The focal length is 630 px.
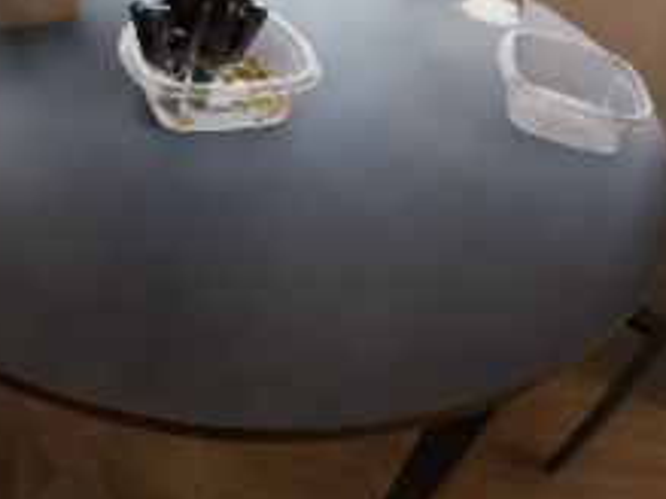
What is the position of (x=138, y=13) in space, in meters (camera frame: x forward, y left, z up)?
(0.432, 0.144, 0.176)

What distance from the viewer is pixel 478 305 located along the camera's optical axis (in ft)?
1.437

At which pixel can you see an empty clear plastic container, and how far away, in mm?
(594,80), 696 mm

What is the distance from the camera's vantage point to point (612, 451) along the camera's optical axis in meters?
1.236

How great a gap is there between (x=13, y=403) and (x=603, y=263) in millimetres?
1023

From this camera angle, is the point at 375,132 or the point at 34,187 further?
the point at 375,132

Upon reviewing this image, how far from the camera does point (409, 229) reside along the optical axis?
1.589 feet

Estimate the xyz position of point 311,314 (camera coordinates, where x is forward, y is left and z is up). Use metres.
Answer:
(0.406, 0.013, -0.042)

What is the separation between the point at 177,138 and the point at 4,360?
0.841 feet

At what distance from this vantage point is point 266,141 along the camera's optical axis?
1.758 ft

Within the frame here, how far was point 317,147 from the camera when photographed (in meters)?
0.543

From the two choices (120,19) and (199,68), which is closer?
(199,68)

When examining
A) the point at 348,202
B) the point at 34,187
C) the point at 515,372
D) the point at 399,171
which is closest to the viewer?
the point at 515,372

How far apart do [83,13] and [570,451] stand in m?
1.107

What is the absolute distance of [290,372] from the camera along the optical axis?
0.370m

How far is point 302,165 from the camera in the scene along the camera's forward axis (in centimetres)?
51.9

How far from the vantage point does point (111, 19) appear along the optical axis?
26.09 inches

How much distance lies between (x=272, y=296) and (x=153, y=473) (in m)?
0.775
